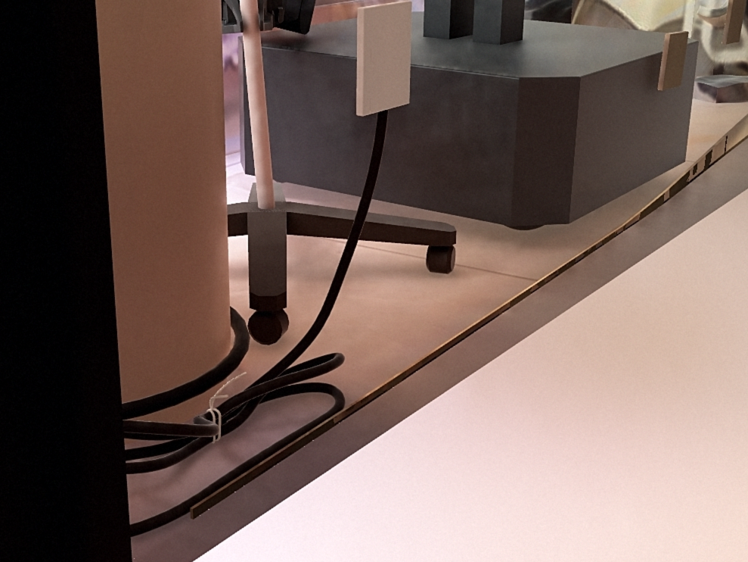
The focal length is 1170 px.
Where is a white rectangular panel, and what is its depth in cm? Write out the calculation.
Position in the image: (388, 34)
Edge pixels: (383, 110), (384, 3)
Span in the image = √((384 − 383)² + (110 − 3)²) = 107 px
Physical span ≈ 9.7 cm
Distance = focal length × physical span / span in the image = 1170 × 9.7 / 107 = 106.1 cm
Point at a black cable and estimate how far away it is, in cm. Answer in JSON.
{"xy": [368, 192], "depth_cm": 113.4}
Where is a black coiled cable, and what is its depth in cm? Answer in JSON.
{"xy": [326, 360], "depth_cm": 120.3}
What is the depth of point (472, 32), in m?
1.97
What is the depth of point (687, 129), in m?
2.01
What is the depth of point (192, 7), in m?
1.03
